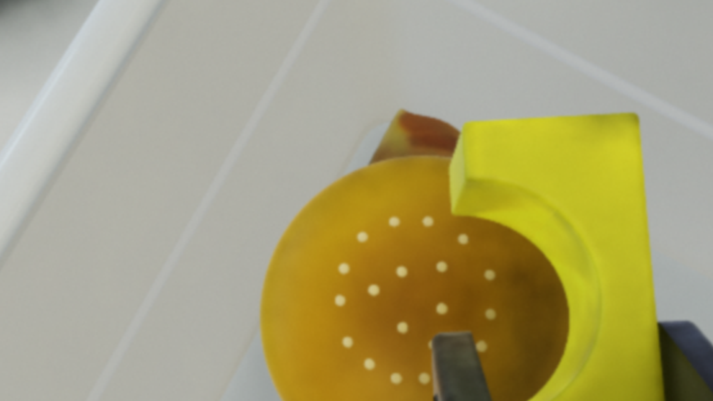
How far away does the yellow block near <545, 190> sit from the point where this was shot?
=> 0.163 metres
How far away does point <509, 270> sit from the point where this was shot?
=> 0.208 metres
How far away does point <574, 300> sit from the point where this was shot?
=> 0.182 metres
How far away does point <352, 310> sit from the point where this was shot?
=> 0.204 metres
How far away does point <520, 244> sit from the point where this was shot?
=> 0.211 metres
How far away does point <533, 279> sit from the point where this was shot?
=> 0.209 metres
